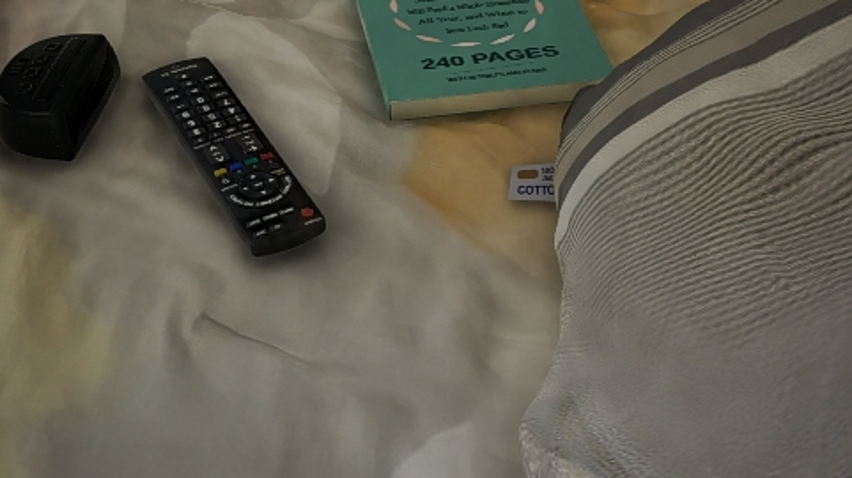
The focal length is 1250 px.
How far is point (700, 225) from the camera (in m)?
0.585
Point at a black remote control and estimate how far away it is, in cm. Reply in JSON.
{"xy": [185, 103], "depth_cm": 85.2}
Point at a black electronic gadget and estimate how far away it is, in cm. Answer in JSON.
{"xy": [71, 100], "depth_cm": 82.8}
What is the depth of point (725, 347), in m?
0.489
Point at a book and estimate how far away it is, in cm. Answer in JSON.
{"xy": [463, 48], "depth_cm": 92.0}
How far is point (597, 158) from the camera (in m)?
0.713
